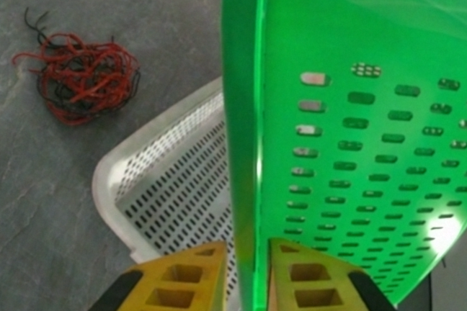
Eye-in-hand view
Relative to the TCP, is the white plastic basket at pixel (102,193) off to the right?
no
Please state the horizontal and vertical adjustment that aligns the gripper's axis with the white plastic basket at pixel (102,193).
left by 10.1 centimetres and down by 2.3 centimetres
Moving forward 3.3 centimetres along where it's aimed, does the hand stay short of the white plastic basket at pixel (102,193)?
yes
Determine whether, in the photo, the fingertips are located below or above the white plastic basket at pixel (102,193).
below
